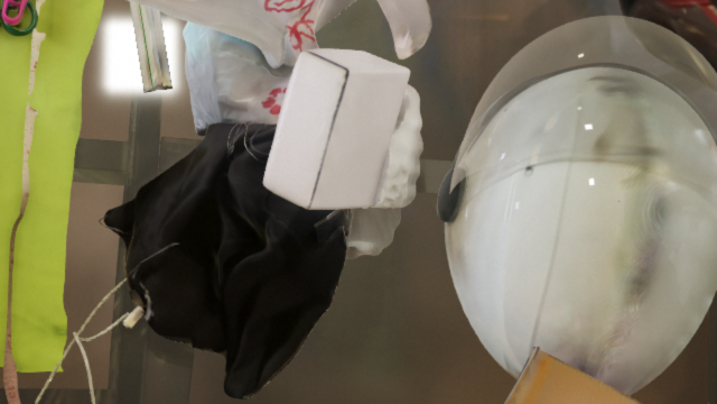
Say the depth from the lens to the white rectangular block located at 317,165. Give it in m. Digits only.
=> 1.50
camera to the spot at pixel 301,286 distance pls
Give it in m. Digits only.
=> 1.60
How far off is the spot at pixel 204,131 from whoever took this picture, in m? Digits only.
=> 1.64
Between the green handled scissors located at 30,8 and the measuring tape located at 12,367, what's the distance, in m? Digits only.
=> 0.32
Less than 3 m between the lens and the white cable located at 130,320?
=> yep
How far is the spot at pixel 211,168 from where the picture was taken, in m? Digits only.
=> 1.58
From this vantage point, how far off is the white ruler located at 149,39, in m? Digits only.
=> 1.66
